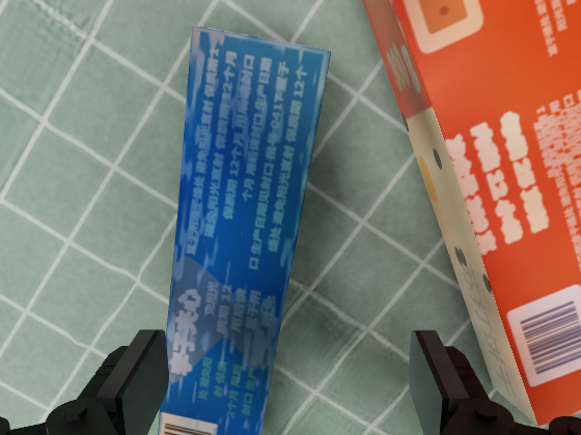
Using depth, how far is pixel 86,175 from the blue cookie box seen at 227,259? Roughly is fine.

4 in

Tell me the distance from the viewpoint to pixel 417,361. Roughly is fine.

6 in

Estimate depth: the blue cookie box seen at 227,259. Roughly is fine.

8 in

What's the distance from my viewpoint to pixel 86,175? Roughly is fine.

10 in

